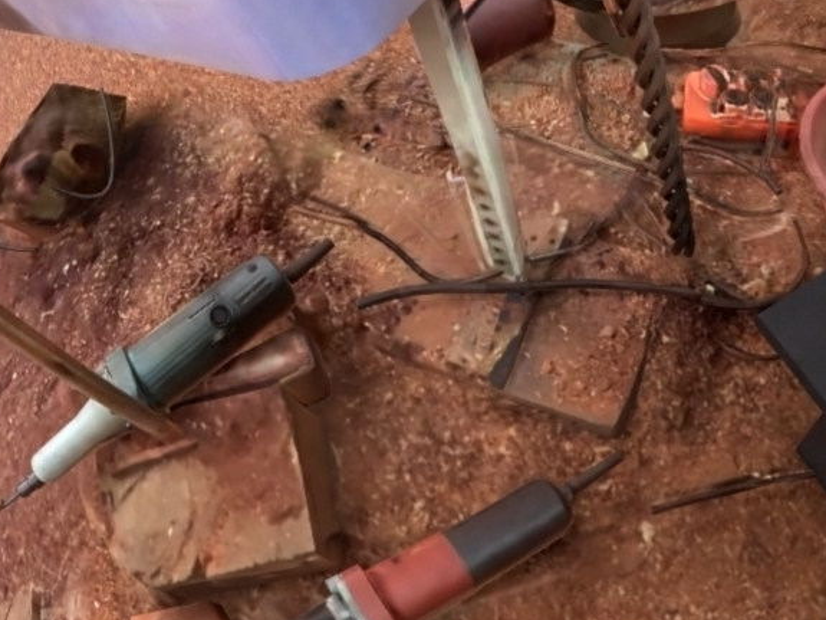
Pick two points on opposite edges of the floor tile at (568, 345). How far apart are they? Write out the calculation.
True size: about 11.1 cm
Opposite edges: (525, 331), (643, 370)
Size in the image = sqrt((643 - 525)^2 + (370 - 331)^2) = 124 px
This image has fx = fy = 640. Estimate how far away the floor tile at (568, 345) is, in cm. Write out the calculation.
Depth = focal length * true size / size in the image = 640 * 11.1 / 124 = 57.3 cm
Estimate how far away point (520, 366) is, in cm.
55.9
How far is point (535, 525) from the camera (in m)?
0.443
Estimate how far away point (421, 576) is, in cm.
40.4
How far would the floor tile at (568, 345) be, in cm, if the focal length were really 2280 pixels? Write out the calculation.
Depth = focal length * true size / size in the image = 2280 * 11.1 / 124 = 204.1 cm
